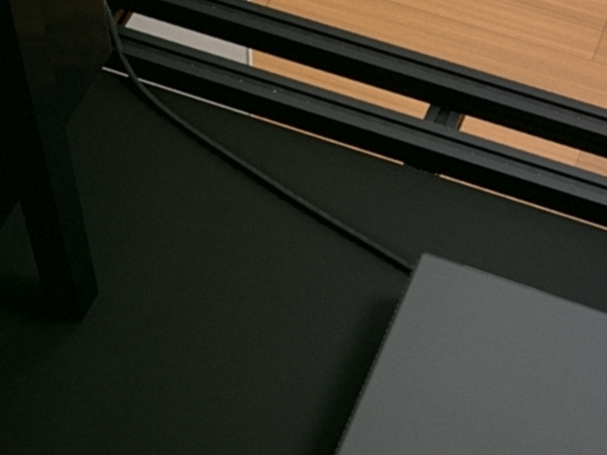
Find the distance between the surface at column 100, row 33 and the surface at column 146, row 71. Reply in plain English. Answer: Close to 219 mm.
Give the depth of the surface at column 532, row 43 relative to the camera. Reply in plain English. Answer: Close to 2330 mm.
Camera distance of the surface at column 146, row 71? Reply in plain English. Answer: Maybe 1277 mm.
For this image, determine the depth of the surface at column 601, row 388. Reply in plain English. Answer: The surface at column 601, row 388 sits about 1024 mm away.
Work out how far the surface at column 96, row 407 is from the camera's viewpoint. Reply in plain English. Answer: About 1087 mm.
